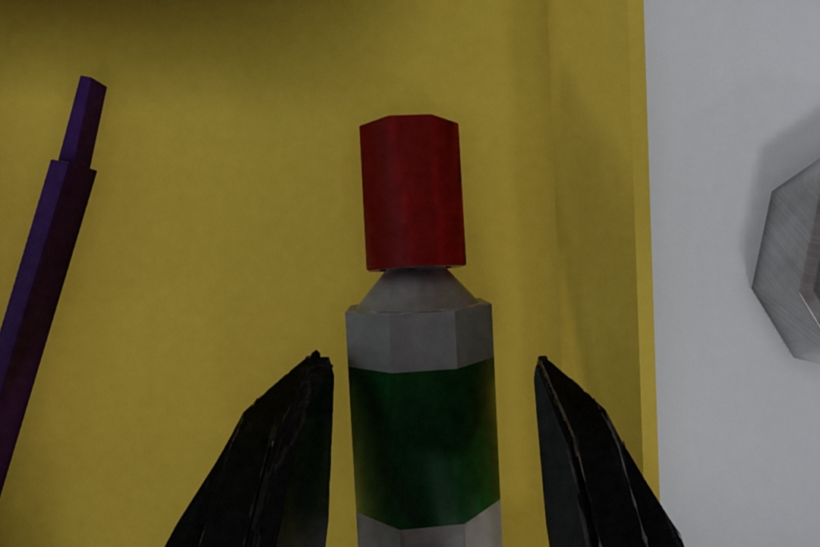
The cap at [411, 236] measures 2.2 centimetres across.
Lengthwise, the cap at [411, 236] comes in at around 3.2 centimetres.
